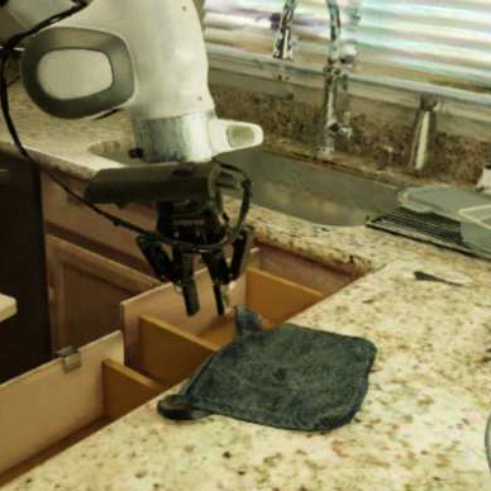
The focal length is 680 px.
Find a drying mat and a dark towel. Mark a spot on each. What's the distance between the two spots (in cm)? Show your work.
Drying mat: pixel (433, 229), depth ≈ 126.2 cm
Dark towel: pixel (241, 387), depth ≈ 73.0 cm
Difference across the image ≈ 34.2 cm
Depth difference = 126.2 − 73.0 = 53.2 cm
Total distance = √(difference across the image² + depth difference²) = √(34.2² + 53.2²) = 63.2 cm
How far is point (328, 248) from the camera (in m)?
1.167
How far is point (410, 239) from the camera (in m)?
1.228
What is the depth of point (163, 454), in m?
0.637
